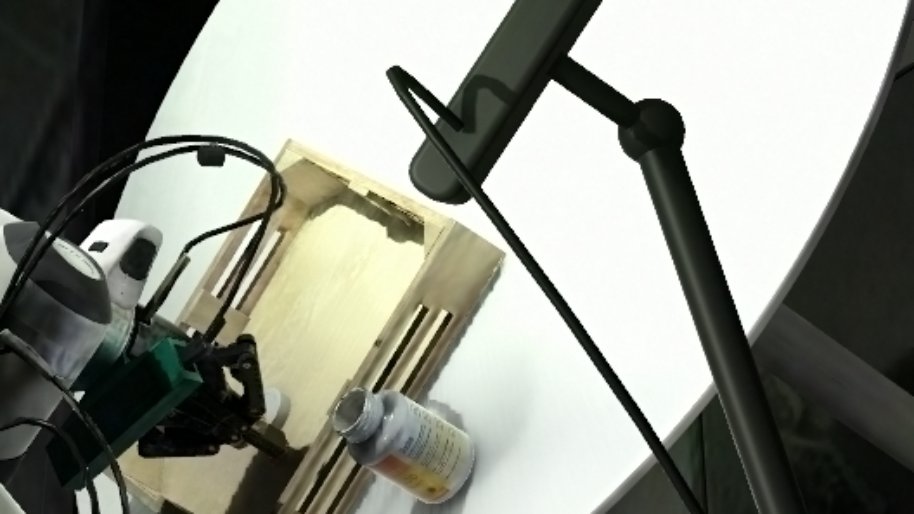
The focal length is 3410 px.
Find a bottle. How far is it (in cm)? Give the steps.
Position in the image: (416, 443)
Opposite edges: (337, 403), (465, 479)
Size in the image = √((465 - 337)² + (479 - 403)²) = 149 px
Physical size ≈ 10.3 cm
Depth = focal length × physical size / size in the image = 3410 × 10.3 / 149 = 235.7 cm
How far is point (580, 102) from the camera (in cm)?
246.1
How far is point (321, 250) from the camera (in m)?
2.642
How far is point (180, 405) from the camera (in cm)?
248.3
